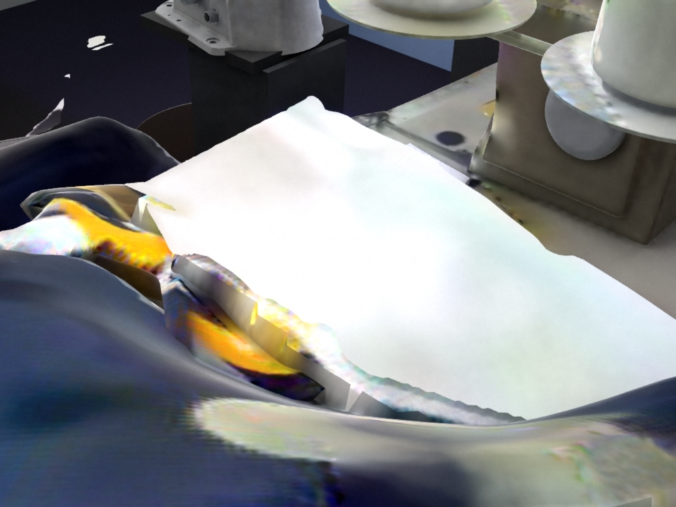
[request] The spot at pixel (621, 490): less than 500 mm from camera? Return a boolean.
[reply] true
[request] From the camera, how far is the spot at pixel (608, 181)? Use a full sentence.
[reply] Relative to the camera, the spot at pixel (608, 181) sits at a depth of 814 mm.
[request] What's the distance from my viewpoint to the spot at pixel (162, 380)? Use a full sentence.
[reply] The distance from the camera to the spot at pixel (162, 380) is 460 mm.
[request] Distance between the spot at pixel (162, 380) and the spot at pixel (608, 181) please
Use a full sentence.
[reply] A straight line from the spot at pixel (162, 380) to the spot at pixel (608, 181) would be 492 mm long.
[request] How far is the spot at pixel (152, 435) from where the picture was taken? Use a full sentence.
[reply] The spot at pixel (152, 435) has a depth from the camera of 384 mm.
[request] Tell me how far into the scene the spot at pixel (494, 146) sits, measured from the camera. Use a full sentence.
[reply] The distance from the camera to the spot at pixel (494, 146) is 885 mm.
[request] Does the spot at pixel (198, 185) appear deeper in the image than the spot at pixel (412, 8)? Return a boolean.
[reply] true
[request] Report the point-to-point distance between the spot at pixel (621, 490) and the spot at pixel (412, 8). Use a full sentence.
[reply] The segment joining the spot at pixel (621, 490) and the spot at pixel (412, 8) has a length of 299 mm.
